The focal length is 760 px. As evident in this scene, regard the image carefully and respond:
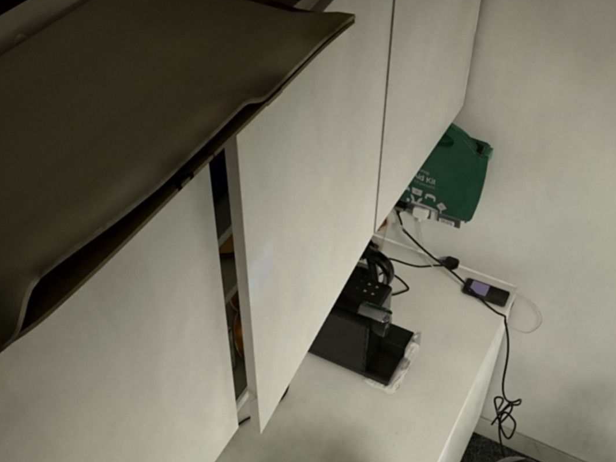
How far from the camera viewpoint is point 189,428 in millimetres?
1240

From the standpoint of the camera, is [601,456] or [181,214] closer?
[181,214]

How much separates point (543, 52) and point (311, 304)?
0.998m

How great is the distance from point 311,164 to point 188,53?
328 mm

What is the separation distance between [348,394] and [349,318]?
0.843 feet

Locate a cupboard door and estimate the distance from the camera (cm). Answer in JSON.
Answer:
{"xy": [431, 59], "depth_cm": 174.9}

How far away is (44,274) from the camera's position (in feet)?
2.184

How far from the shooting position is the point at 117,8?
1075 millimetres

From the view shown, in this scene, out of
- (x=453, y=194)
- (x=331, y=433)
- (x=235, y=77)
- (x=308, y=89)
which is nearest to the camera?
(x=235, y=77)

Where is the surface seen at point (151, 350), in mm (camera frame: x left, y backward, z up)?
(211, -1037, -162)

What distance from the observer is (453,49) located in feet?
6.234

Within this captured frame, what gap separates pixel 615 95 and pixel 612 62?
9.4cm

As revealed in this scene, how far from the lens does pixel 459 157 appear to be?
221.0cm

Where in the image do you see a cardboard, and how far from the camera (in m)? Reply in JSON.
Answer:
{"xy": [172, 102], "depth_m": 0.906}

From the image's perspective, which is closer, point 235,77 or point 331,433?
point 235,77

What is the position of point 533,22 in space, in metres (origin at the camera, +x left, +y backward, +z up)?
(-0.582, -1.950, 0.539)

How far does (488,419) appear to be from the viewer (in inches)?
121.61

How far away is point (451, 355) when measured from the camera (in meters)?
2.353

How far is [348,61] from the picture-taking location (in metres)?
1.272
